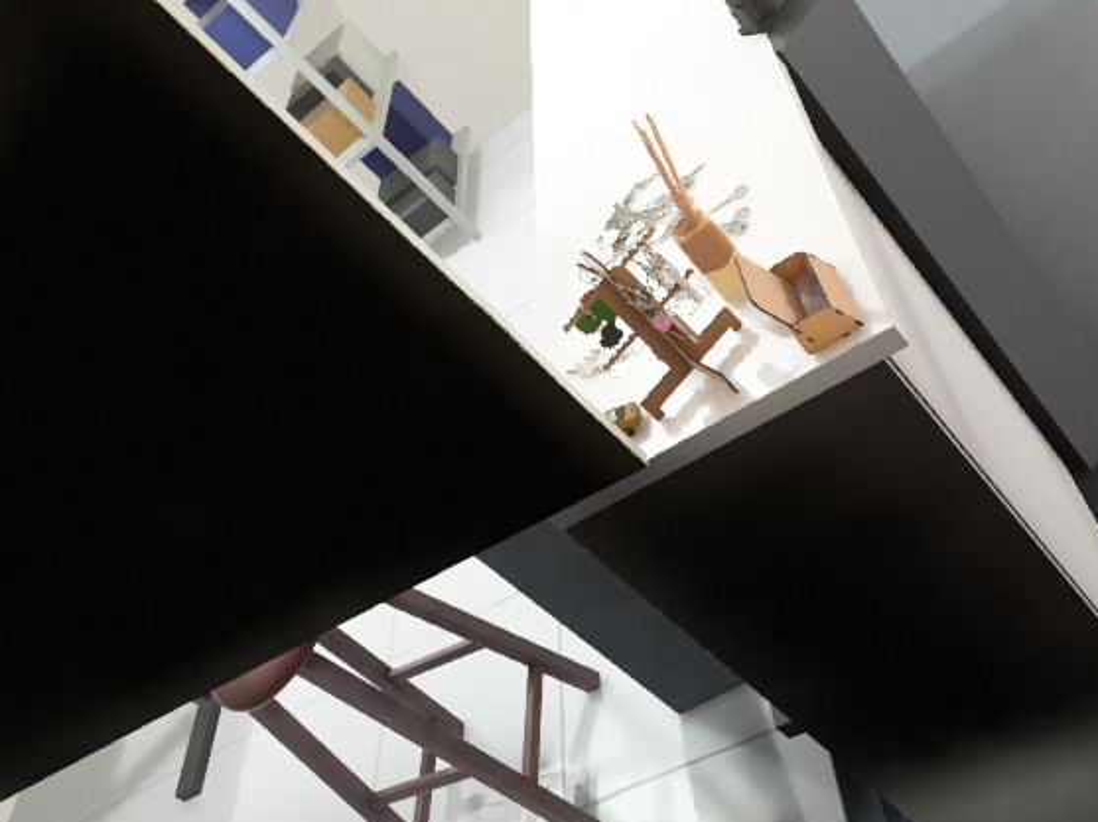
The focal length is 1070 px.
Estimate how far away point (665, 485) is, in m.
1.09
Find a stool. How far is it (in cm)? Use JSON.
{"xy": [434, 738], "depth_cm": 176.7}
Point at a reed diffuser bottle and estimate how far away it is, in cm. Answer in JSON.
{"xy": [718, 273], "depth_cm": 110.7}
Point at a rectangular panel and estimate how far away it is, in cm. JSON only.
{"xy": [219, 448], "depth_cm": 105.3}
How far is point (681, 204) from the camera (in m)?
1.10
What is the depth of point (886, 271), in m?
1.32
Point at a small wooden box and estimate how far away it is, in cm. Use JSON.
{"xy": [777, 290], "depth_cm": 102.6}
